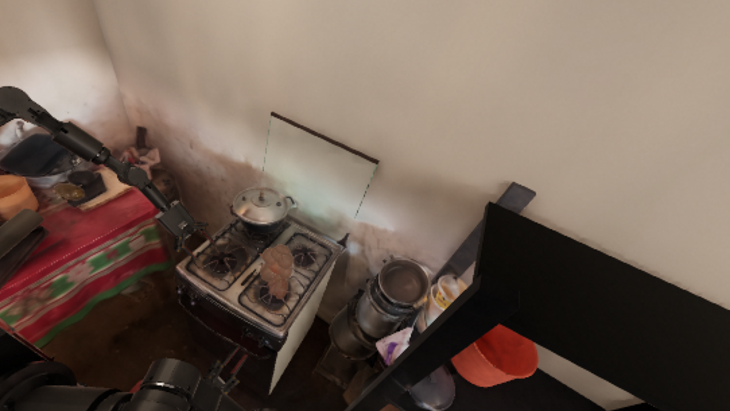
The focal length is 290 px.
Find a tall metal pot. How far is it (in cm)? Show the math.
Position in the image: (376, 321)
Edges: (360, 296), (398, 326)
Apparent size = √((398 - 360)² + (326 - 296)²) = 48 px
Actual size ≈ 21.7 cm
Depth = focal length · actual size / apparent size = 290 · 21.7 / 48 = 131.1 cm
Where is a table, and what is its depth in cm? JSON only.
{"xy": [78, 295], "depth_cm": 136.5}
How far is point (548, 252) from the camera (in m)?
0.829
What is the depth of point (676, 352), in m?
0.675
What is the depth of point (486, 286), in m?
0.625
